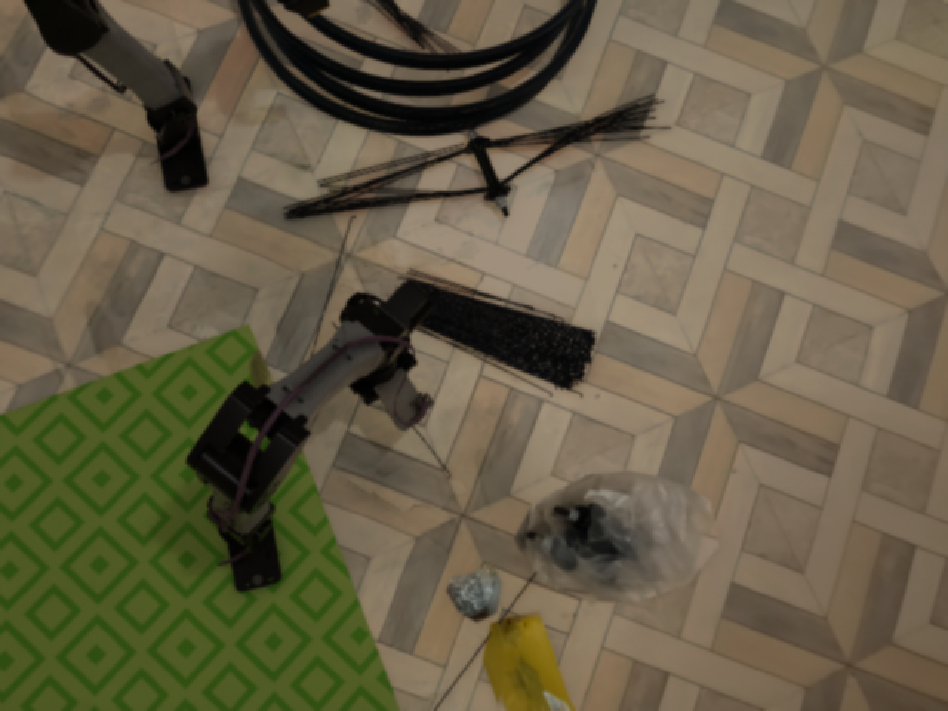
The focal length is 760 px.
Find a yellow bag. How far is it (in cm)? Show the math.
Pixel: (535, 679)
Opposite edges: (490, 680), (555, 659)
Apparent span = sqrt((555 - 490)^2 + (680 - 659)^2) = 68 px
Real span ≈ 10.7 cm
Distance from the camera = focal length * real span / apparent span = 760 * 10.7 / 68 = 119.6 cm
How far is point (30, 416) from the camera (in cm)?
118.8
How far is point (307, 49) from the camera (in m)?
1.236
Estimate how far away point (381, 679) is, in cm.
116.6
